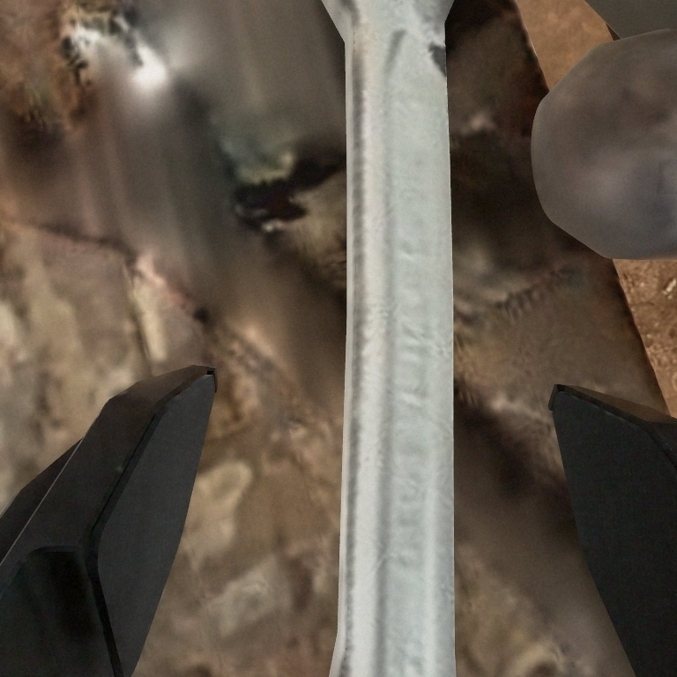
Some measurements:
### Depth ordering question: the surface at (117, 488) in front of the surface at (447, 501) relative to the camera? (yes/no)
yes

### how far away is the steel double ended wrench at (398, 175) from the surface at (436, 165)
The steel double ended wrench at (398, 175) lies at a distance from the surface at (436, 165) of about 0.3 inches.

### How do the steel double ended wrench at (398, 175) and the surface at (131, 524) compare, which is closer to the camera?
For the steel double ended wrench at (398, 175) versus the surface at (131, 524), closer to the camera is the surface at (131, 524).

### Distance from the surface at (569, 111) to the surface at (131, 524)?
Straight-line distance, the surface at (131, 524) to the surface at (569, 111): 3.3 inches.

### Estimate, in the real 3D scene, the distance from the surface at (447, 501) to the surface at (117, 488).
The direct distance between the surface at (447, 501) and the surface at (117, 488) works out to 2.5 inches.

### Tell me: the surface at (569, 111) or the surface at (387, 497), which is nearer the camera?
Weighing the surface at (569, 111) against the surface at (387, 497) for camera distance, the nearer is the surface at (569, 111).

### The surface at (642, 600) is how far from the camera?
Looking through the camera, the surface at (642, 600) is about 2.9 inches away.

